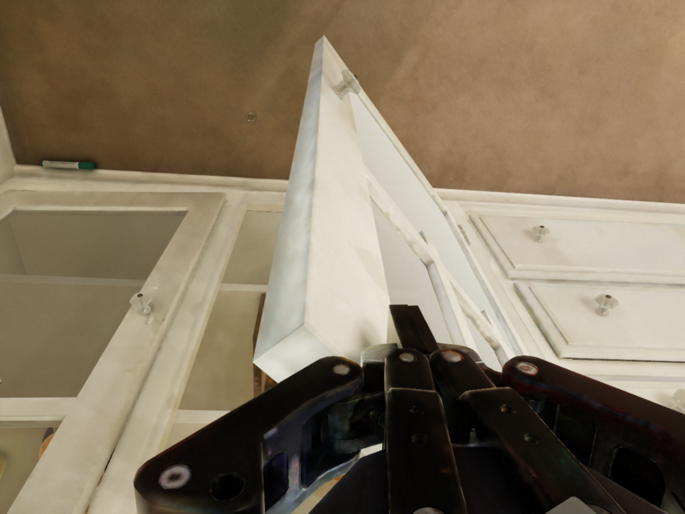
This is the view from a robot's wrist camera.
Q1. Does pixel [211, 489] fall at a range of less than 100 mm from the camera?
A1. yes

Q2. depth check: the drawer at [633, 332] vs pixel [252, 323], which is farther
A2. pixel [252, 323]

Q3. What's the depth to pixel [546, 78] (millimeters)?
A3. 1047 mm

